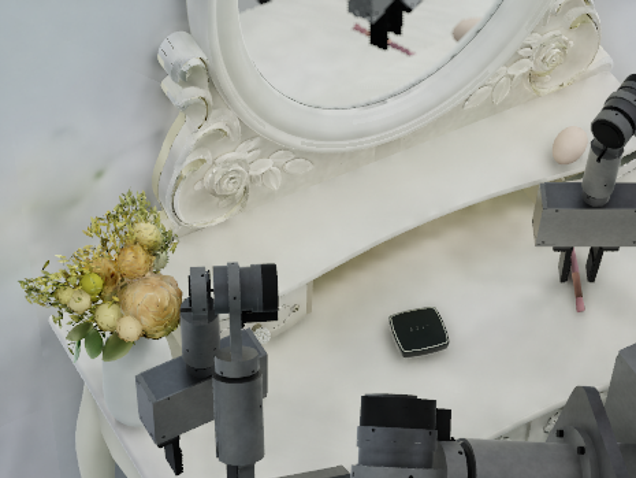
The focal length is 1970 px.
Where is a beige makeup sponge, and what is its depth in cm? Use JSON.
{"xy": [566, 140], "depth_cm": 269.1}
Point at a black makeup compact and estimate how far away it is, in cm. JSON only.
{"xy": [405, 325], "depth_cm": 261.2}
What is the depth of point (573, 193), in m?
2.554
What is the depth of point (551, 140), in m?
2.739
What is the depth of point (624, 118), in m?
2.428
